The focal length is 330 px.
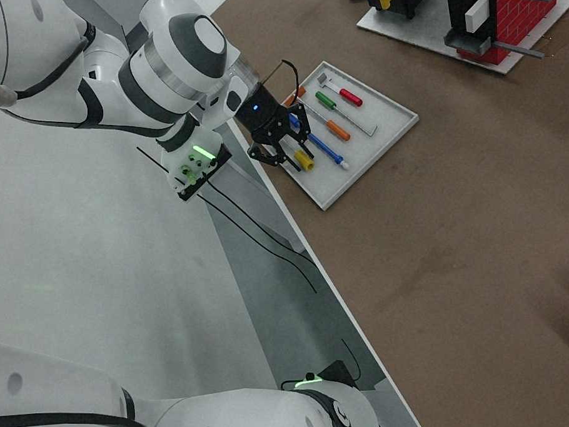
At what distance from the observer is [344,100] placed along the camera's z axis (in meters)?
0.69

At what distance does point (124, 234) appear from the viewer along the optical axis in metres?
1.17

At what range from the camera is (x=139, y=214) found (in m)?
1.33

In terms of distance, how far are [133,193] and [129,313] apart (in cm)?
60.6

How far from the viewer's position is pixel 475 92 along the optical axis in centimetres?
54.8

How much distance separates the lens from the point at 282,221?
1.38 metres

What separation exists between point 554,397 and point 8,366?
48.9 centimetres

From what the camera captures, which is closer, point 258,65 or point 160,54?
point 160,54

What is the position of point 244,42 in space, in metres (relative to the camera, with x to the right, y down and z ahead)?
(-0.119, -0.508, 0.994)

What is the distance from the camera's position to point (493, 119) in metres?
0.51

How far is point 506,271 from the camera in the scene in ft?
1.40

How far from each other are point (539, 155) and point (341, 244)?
12.37 inches

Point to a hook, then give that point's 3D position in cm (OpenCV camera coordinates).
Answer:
(319,94), at (7.5, -25.5, 71.1)

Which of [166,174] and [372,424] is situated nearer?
[372,424]

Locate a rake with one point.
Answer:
(347, 137)

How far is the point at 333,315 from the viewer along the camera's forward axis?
4.281 ft

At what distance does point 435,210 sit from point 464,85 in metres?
0.23

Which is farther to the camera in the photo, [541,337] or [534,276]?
[534,276]

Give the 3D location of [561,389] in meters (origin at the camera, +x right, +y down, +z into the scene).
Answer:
(0.304, 0.193, 0.356)
